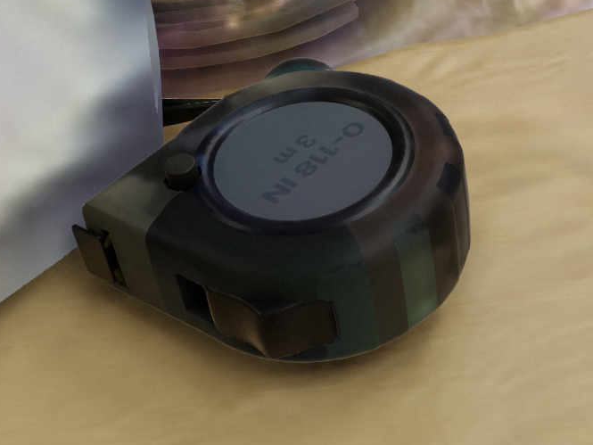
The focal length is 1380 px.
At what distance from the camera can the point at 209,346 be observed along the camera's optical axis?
10.70 inches

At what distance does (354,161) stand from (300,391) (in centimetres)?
4.5

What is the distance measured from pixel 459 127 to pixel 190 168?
80 mm

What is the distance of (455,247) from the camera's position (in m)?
0.255

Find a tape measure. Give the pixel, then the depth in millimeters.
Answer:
(334,215), 244 millimeters

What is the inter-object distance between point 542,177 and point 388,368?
6.2cm

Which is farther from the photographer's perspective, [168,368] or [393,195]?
[168,368]

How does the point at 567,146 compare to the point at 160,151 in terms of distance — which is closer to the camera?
the point at 160,151

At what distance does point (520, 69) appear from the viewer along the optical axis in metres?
0.325

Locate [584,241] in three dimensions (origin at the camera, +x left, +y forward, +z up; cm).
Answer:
(-6.0, 28.4, -0.4)

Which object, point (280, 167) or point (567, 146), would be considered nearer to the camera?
point (280, 167)

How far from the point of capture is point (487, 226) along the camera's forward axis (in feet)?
0.949

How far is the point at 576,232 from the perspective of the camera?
0.939 ft

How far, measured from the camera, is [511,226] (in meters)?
0.289

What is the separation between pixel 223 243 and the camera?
0.803 ft

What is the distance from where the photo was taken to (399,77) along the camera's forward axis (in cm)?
32.6

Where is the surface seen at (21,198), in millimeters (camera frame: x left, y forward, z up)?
(56, 283, 5)
